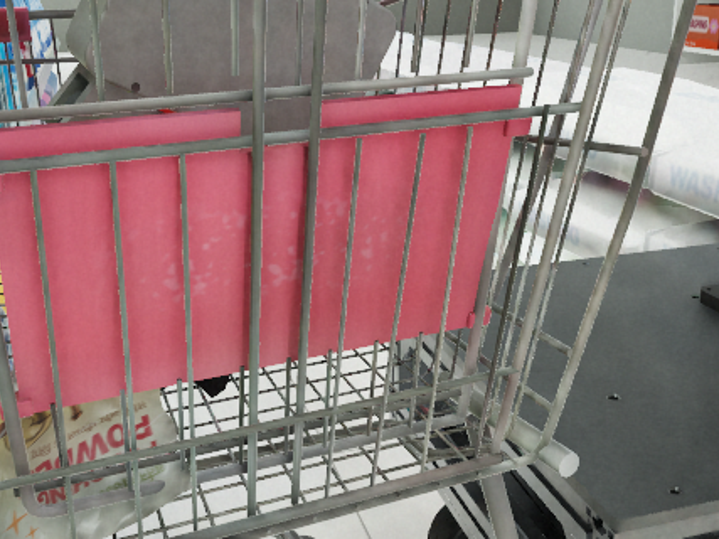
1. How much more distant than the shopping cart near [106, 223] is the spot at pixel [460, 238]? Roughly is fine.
9 cm
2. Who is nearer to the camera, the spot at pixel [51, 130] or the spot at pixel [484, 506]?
the spot at pixel [51, 130]
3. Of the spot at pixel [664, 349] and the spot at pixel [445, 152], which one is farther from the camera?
the spot at pixel [664, 349]
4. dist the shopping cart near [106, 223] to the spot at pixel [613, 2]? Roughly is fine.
27 cm
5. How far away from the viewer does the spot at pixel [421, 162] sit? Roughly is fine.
44 cm
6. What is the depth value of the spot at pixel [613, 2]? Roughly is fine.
44 cm
